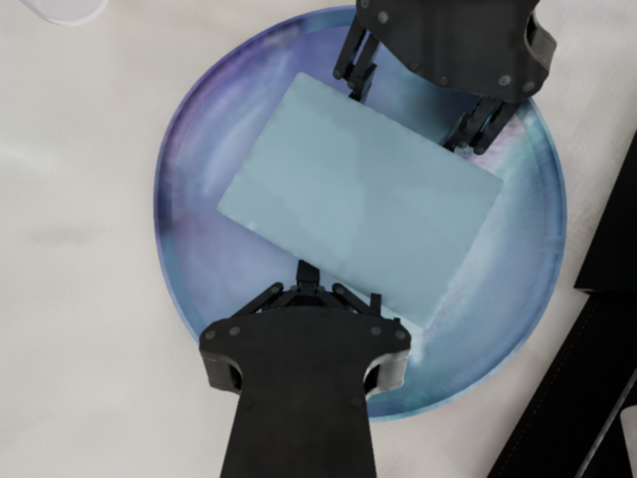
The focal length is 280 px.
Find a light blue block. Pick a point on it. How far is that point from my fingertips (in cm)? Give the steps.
Where the fingertips would meet: pixel (308, 268), depth ≈ 18.2 cm
Light blue block: pixel (400, 231), depth ≈ 15.7 cm
Ahead = object depth − fingertip depth = 15.7 − 18.2 = -2.5 cm
Right of the fingertips ≈ 5.1 cm
Down from the fingertips ≈ -2.3 cm
Straight-line distance = √(ahead² + right² + down²) = √((-2.5)² + 5.1² + (-2.3)²) = 6.1 cm
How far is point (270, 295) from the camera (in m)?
0.148
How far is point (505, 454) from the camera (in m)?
0.179
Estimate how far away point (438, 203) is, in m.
0.158
